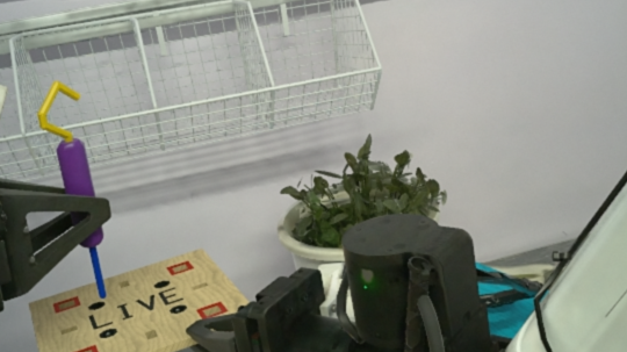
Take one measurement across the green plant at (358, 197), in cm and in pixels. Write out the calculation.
Physical span: about 16.2 cm
Edge pixels: (277, 231), (421, 171)
Span in the image = sqrt((421 - 277)^2 + (231 - 171)^2) = 156 px
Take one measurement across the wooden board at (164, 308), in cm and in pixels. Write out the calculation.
Physical span: about 15.2 cm
Edge pixels: (38, 350), (234, 285)
Span in the image = sqrt((234 - 38)^2 + (350 - 285)^2) = 206 px
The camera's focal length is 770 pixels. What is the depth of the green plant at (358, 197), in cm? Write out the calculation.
Distance = focal length * physical span / span in the image = 770 * 16.2 / 156 = 80.0 cm
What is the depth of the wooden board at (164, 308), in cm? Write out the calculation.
Distance = focal length * physical span / span in the image = 770 * 15.2 / 206 = 56.8 cm
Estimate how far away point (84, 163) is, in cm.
53.1
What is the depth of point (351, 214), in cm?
80.1
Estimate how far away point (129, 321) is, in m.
0.591
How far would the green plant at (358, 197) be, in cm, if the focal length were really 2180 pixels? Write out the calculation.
Distance = focal length * physical span / span in the image = 2180 * 16.2 / 156 = 226.4 cm
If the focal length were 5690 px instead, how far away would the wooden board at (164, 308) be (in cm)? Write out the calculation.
Distance = focal length * physical span / span in the image = 5690 * 15.2 / 206 = 419.8 cm
